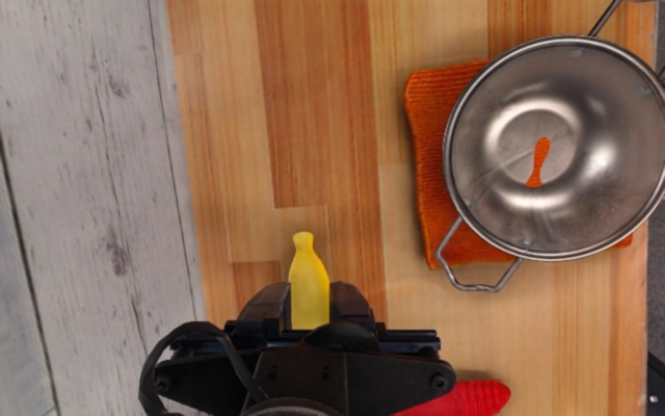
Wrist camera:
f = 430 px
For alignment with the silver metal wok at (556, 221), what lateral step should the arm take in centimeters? 12.0 cm to the right
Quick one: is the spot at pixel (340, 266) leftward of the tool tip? no
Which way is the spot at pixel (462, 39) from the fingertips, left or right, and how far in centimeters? 7.7 cm to the right
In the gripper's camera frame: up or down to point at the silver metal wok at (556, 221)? up
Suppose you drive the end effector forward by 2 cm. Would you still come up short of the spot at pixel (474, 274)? yes
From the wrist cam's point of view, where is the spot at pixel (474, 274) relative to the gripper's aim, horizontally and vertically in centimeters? 8.9 cm to the right, then 0.3 cm up
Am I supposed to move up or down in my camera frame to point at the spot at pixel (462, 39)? up
